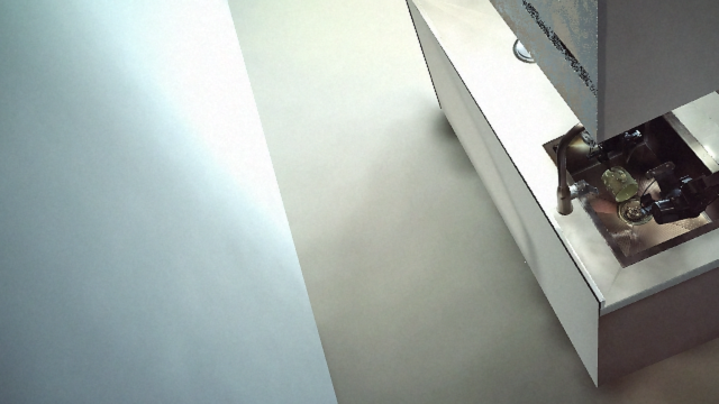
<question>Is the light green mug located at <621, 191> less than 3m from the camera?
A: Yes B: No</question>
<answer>A</answer>
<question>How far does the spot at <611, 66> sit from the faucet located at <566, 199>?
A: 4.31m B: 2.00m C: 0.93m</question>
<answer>C</answer>
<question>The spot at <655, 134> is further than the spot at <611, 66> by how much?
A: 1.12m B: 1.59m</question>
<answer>A</answer>
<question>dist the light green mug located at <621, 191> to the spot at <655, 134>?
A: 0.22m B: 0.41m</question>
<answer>A</answer>
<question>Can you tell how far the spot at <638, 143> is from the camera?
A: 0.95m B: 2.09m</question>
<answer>B</answer>
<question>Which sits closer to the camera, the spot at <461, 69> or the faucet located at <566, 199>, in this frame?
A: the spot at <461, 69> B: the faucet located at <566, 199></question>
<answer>B</answer>
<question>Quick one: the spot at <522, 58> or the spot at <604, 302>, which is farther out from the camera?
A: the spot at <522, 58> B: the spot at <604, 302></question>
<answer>A</answer>
